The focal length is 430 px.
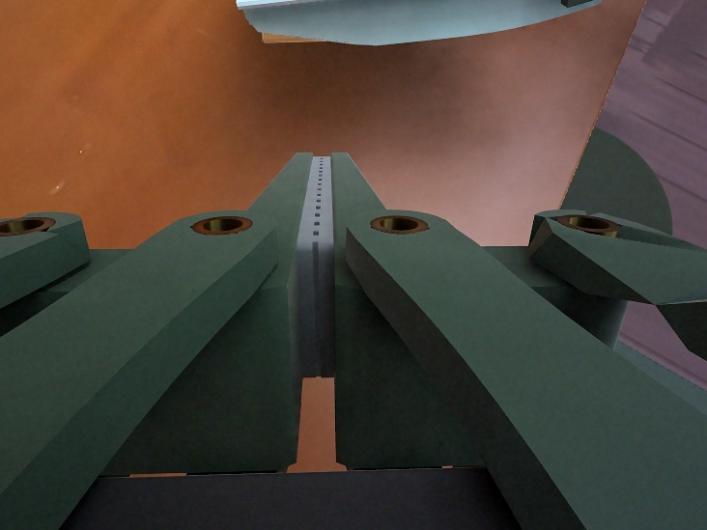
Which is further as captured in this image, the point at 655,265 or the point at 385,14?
the point at 385,14

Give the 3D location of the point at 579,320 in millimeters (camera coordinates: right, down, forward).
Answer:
(23, 6, 44)

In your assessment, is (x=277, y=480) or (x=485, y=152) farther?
(x=485, y=152)

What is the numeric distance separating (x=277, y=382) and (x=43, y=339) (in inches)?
0.97

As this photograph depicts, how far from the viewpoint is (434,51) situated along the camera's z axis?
240mm

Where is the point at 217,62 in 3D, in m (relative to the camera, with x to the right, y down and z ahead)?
(-0.074, -0.110, 0.231)

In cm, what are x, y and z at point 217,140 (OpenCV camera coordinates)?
(-6.9, -6.4, 21.8)

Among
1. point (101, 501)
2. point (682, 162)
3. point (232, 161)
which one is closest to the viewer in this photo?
point (101, 501)

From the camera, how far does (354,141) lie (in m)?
0.222

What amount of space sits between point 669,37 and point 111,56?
149.6 cm

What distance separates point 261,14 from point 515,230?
0.480ft

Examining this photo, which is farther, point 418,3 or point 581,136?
point 581,136

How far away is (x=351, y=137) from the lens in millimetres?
222

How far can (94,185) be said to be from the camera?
207 millimetres

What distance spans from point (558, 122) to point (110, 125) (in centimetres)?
23.4

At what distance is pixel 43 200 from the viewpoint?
204mm

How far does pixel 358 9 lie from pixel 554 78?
138mm

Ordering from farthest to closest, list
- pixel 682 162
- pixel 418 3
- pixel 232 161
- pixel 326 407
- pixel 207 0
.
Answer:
pixel 682 162 > pixel 207 0 > pixel 232 161 > pixel 326 407 > pixel 418 3

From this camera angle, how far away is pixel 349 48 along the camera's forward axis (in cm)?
23.8

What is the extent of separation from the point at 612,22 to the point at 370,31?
17.9 cm

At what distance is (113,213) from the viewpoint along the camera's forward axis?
20.4 centimetres

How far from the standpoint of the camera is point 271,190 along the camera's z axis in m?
0.076

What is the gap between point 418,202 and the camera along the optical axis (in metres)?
0.214
